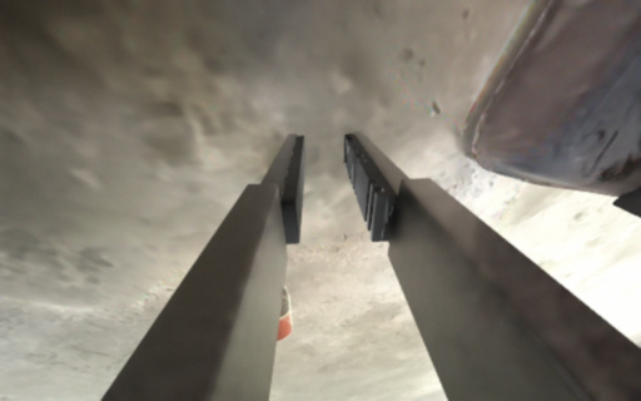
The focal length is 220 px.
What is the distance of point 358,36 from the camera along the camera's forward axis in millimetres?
150

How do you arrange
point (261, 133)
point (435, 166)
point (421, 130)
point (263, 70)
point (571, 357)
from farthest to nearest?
1. point (435, 166)
2. point (421, 130)
3. point (261, 133)
4. point (263, 70)
5. point (571, 357)

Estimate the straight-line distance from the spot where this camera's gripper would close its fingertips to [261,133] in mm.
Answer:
101

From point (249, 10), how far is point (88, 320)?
1.219 feet

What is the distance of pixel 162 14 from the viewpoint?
0.126m

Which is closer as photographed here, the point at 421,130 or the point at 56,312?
the point at 421,130

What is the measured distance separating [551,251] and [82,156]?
62.1cm

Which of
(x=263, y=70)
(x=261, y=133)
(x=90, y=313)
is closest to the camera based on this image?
(x=263, y=70)

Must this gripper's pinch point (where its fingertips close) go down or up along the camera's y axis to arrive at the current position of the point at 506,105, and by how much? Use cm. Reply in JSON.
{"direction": "up", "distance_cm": 5.2}

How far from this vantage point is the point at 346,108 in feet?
0.574

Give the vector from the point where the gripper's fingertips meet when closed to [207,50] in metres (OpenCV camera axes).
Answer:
(-0.075, -0.074, 0.047)

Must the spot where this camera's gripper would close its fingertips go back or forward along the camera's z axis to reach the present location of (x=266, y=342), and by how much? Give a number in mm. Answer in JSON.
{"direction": "back", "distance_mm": 65}

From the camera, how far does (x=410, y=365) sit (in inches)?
22.63

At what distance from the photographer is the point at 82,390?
34.4cm

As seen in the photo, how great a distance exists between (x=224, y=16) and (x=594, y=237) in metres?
0.604

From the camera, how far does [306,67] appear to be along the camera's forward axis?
154 millimetres

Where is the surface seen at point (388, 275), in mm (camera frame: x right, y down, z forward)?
(101, 111, 320)

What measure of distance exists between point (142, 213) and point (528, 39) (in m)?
0.337

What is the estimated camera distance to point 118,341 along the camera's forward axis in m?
0.291

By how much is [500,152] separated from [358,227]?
0.148m

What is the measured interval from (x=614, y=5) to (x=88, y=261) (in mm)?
440

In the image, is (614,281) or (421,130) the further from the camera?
(614,281)

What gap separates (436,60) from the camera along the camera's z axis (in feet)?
0.549

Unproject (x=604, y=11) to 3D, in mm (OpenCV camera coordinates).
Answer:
(166, -110, 126)

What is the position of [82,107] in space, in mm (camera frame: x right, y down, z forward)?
(-159, -62, 144)

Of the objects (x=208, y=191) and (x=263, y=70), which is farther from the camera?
(x=208, y=191)

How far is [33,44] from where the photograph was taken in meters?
0.124
